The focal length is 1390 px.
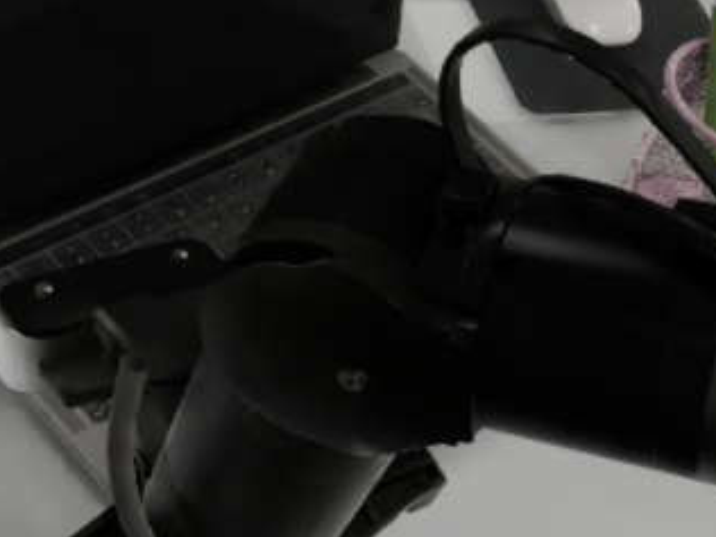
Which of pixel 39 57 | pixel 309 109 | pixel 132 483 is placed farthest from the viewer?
pixel 309 109

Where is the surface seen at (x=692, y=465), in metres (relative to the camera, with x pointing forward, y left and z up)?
(0.281, -0.069, -0.041)

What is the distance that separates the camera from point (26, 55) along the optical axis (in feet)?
1.976

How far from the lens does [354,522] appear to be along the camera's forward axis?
44.9cm

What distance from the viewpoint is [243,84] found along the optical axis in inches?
27.64

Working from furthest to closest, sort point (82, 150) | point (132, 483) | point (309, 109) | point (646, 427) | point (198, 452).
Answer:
point (309, 109) → point (82, 150) → point (198, 452) → point (132, 483) → point (646, 427)

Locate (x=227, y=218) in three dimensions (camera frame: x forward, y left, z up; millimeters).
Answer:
(663, 61, 23)

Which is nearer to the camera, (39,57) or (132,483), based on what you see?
(132,483)

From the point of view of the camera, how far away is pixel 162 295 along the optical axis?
0.427 m

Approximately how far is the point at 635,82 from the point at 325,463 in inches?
5.07

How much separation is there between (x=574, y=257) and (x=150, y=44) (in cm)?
40.4

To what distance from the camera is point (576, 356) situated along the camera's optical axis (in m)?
0.278

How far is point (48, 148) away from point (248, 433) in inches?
13.19

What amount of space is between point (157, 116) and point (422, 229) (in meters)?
0.394

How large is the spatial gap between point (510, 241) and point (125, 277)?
7.04 inches

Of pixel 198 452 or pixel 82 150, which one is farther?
pixel 82 150

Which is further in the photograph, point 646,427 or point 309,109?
point 309,109

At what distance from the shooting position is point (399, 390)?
11.62 inches

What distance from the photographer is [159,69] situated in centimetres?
65.9

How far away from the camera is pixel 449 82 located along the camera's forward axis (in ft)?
0.928

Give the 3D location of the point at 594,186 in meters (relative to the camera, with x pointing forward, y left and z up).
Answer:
(0.287, -0.049, 0.017)

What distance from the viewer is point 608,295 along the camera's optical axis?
0.276 m

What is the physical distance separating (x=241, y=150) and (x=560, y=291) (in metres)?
0.432
